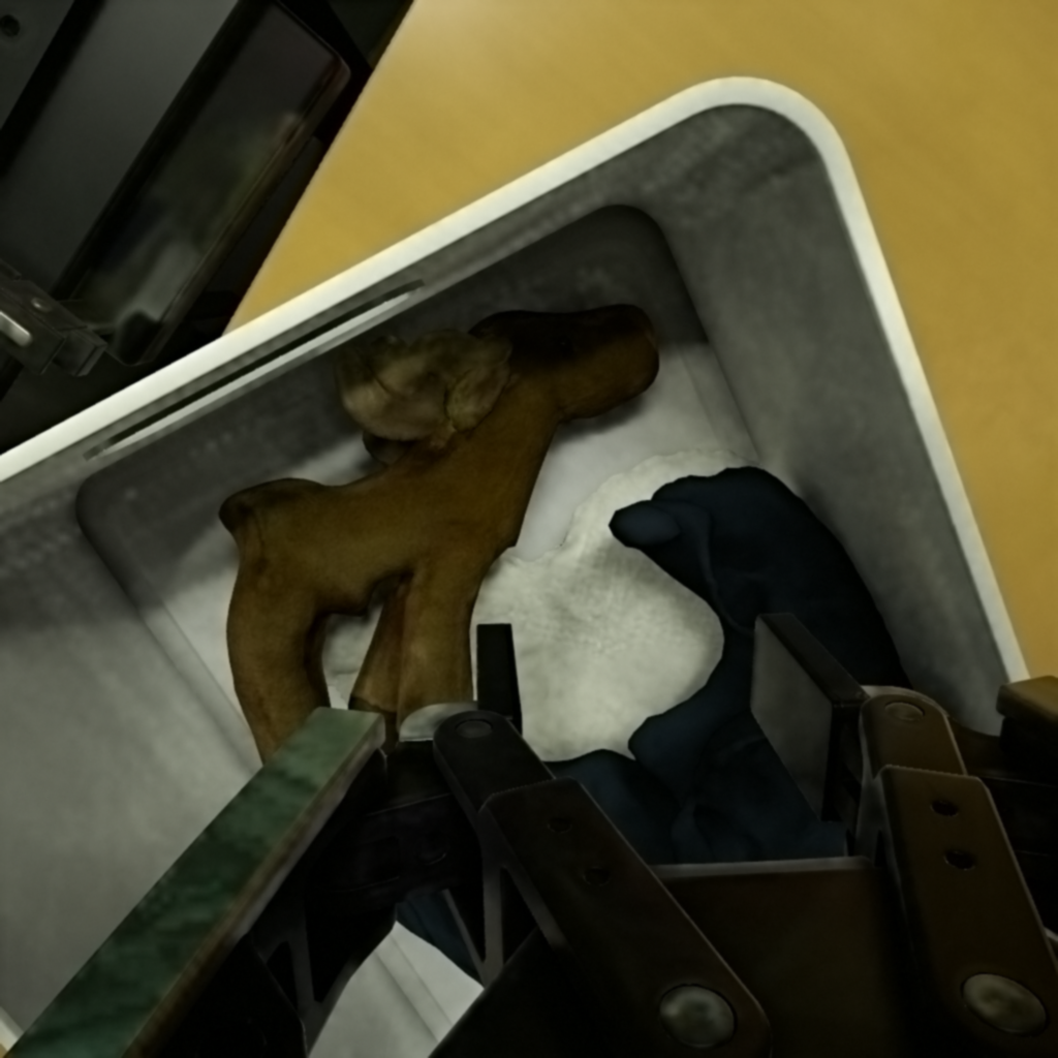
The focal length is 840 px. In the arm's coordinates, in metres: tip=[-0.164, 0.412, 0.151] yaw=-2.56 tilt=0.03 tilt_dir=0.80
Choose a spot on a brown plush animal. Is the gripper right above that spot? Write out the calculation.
Brown plush animal: pixel (523, 366)
Spot straight below the gripper: (565, 456)
Error right in the picture ≈ -0.018 m
Error up in the picture ≈ 0.043 m
Picture right, in the arm's axes = (cos(yaw), sin(yaw)) = (cos(-2.56), sin(-2.56)) = (-0.836, -0.549)
Picture up, in the arm's axes = (-sin(yaw), cos(yaw)) = (0.549, -0.836)
Move = error right × picture right + error up × picture up = -0.018 × (-0.836, -0.549) + 0.043 × (0.549, -0.836) = (0.039, -0.026) m
Goal = tip + move = (-0.164, 0.412) + (0.039, -0.026) = (-0.125, 0.386) m
Distance to move = √(0.039² + (-0.026)²) = 0.047 m
Lined up (within 0.02 m)? 0.047 ≥ 0.02, so no
